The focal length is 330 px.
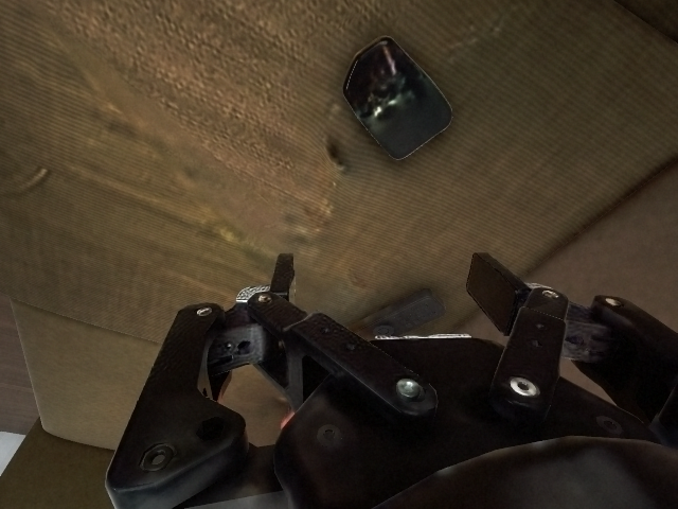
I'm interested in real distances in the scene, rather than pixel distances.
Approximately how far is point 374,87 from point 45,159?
0.264 m

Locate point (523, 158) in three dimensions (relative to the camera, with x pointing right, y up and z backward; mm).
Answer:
(151, 78, -272)

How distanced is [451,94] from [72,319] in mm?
504

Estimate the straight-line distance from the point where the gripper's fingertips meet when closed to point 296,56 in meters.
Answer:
0.149

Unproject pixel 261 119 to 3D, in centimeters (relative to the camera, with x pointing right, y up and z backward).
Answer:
(-5.7, 9.9, -24.4)

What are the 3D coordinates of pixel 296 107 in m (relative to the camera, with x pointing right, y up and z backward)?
(-0.031, 0.106, -0.241)

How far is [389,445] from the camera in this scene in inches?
2.60

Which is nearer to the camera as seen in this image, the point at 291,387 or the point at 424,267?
the point at 291,387

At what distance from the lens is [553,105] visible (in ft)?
0.795

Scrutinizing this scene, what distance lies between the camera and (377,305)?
0.400 meters

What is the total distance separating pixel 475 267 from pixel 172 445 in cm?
13.8

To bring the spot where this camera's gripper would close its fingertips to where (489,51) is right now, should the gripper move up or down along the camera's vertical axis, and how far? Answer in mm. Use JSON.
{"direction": "up", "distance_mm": 136}

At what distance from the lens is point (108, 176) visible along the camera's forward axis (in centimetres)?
27.4

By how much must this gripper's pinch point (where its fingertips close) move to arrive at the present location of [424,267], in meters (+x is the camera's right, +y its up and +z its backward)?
(0.072, -0.012, -0.188)

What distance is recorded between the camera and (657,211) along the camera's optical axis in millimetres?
263

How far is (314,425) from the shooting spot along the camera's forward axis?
2.75 inches

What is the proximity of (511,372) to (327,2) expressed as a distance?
22.2 cm

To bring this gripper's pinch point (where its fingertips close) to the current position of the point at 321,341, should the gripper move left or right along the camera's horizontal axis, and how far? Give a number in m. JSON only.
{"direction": "left", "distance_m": 0.025}

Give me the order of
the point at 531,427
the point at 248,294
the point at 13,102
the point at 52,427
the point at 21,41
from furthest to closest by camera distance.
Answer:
the point at 52,427 > the point at 13,102 > the point at 21,41 > the point at 248,294 > the point at 531,427

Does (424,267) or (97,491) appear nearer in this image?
(424,267)

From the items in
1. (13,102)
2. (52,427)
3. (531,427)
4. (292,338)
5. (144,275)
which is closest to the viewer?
(531,427)

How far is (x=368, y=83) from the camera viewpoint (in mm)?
217

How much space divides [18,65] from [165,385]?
0.271m

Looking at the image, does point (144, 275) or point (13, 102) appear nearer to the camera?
point (13, 102)

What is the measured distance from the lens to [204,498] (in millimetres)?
63

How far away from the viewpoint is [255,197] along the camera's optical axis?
0.290m

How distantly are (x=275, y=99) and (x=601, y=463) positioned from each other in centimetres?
25.1
